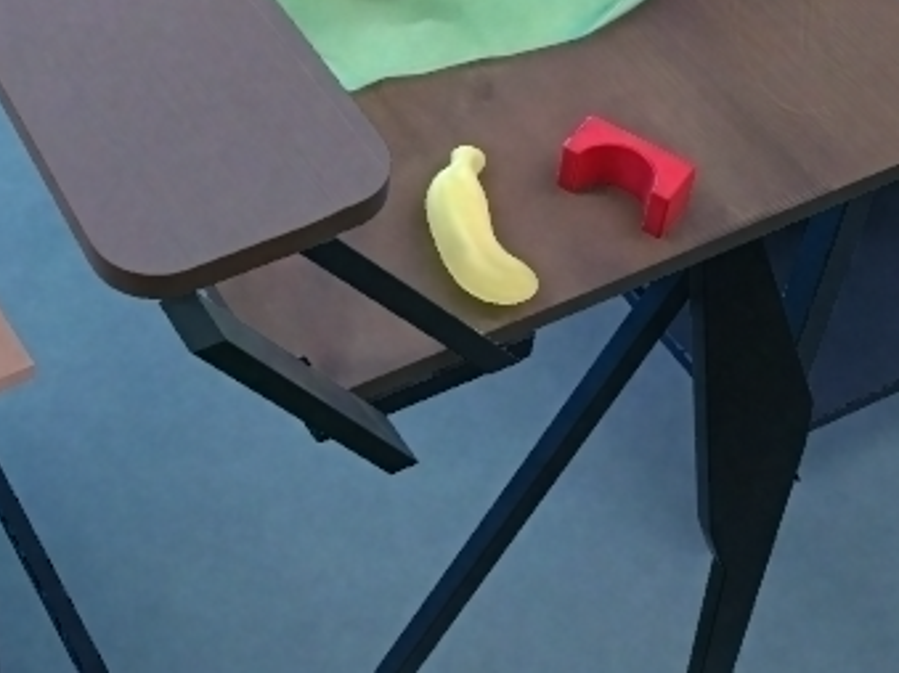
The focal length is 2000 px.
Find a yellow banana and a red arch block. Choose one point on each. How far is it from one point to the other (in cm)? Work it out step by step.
Yellow banana: pixel (446, 213), depth ~ 95.2 cm
Red arch block: pixel (592, 152), depth ~ 98.5 cm
Difference across the image ~ 8.1 cm
Depth difference = 98.5 - 95.2 = 3.3 cm
Total distance = sqrt(difference across the image**2 + depth difference**2) = sqrt(8.1**2 + 3.3**2) = 8.7 cm
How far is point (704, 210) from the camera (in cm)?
99.2
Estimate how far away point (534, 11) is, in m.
1.092
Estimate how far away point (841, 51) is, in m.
1.076
